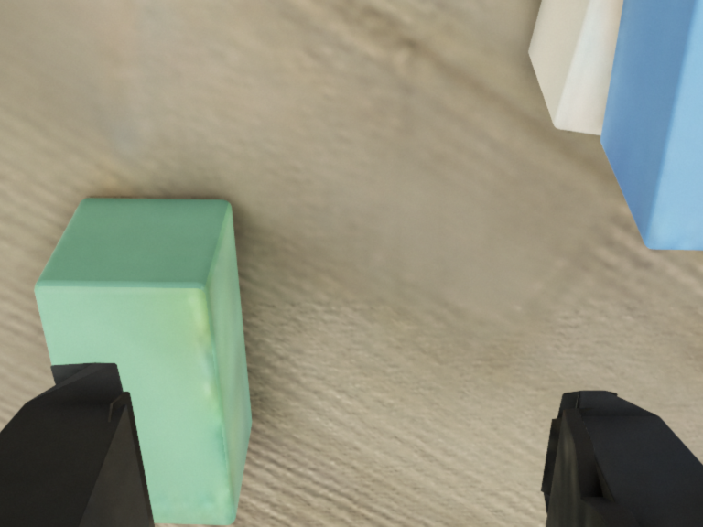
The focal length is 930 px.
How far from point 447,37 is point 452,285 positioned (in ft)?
0.169

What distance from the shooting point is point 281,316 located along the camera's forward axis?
7.51 inches

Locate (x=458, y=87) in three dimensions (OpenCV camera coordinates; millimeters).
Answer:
(19, -31, 162)

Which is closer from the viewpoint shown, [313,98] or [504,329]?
[313,98]

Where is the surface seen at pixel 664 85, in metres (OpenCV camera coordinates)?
(0.035, -0.020, 0.104)

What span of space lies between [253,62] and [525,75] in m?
0.047

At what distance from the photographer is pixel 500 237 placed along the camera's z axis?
0.586 feet

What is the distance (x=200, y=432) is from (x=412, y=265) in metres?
0.052

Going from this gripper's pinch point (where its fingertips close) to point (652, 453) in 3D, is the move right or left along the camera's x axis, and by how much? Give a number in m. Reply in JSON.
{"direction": "right", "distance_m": 0.033}

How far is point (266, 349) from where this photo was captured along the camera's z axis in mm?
196

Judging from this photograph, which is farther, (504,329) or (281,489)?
(281,489)

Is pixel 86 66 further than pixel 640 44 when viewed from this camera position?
Yes

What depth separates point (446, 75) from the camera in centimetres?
16.0

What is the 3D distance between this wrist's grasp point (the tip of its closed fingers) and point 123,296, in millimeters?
54

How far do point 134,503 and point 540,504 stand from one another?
0.440 feet

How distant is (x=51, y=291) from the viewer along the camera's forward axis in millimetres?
152

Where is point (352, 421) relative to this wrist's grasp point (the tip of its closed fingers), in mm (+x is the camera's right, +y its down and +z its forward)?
(1, 13, 91)

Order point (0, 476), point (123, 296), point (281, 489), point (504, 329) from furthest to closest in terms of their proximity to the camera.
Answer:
point (281, 489)
point (504, 329)
point (123, 296)
point (0, 476)

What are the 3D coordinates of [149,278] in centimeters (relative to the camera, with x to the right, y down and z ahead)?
(-3.3, 0.2, 15.3)

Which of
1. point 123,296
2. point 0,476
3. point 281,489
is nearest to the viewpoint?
point 0,476

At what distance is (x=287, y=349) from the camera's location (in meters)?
0.196

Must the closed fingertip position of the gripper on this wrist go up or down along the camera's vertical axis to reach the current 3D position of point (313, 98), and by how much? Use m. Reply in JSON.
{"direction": "up", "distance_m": 0.051}

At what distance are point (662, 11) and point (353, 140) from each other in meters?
0.072

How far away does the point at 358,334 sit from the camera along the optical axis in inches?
7.59

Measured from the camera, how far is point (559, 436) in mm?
106

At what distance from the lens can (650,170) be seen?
108 mm

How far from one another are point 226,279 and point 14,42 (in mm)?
54
